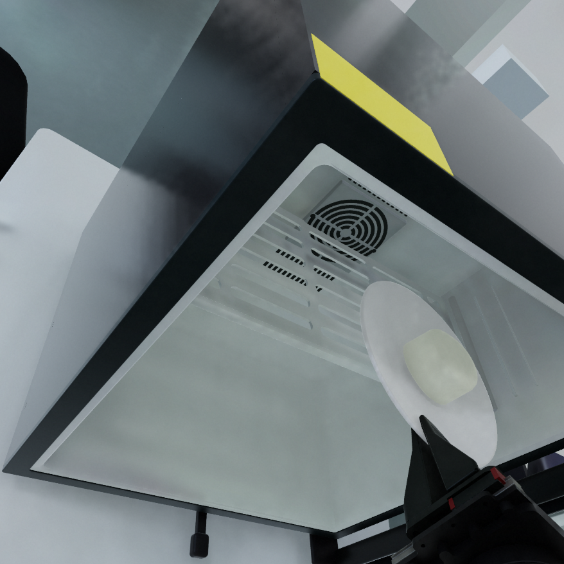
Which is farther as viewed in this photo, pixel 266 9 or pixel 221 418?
pixel 221 418

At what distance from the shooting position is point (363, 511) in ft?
2.012

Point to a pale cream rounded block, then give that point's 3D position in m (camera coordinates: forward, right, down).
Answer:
[434, 365], at (0.366, 0.112, 0.061)

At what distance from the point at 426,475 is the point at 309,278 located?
0.710ft

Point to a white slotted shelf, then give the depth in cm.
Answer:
(230, 309), 37.8 cm

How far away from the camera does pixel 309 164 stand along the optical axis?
0.771 feet

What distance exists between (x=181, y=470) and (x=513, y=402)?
14.24 inches

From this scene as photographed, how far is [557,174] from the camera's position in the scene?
515mm

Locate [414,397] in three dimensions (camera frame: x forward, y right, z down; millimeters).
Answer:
(365, 96, 85)

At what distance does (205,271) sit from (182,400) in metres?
0.365

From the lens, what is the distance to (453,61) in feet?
1.737

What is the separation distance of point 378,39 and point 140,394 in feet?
1.453

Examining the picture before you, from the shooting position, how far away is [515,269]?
0.294 meters

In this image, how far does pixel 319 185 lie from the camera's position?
1.663 ft

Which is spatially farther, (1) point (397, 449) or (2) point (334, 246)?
(1) point (397, 449)

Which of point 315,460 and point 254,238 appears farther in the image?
point 315,460

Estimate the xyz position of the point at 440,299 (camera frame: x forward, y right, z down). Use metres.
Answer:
(0.634, 0.201, 0.022)

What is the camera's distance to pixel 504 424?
1.670ft

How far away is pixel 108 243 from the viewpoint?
47.5cm
